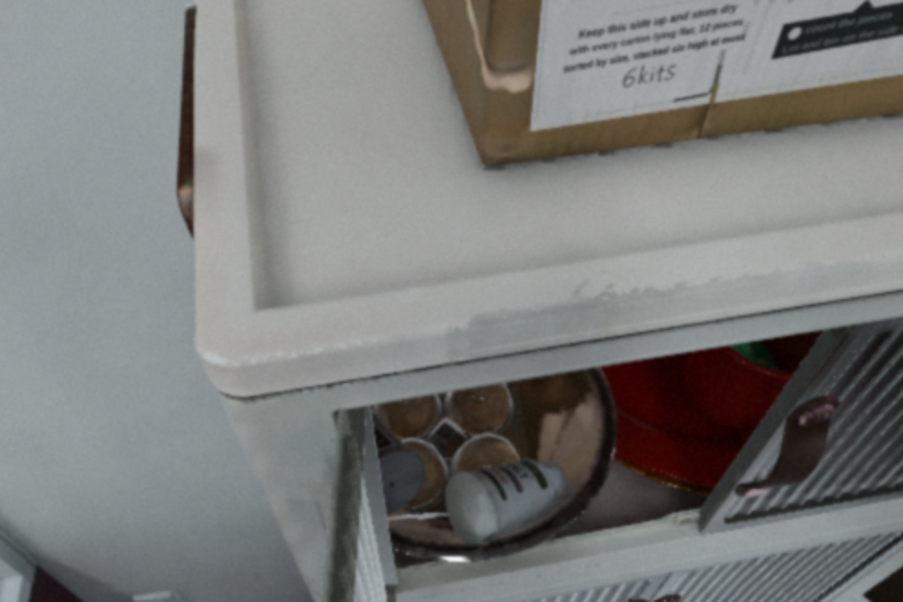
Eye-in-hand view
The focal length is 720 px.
Could you tell me the width of the salt shaker at <515, 498>?
38 millimetres
Quick question, how long is the salt shaker at <515, 498>?
74 millimetres
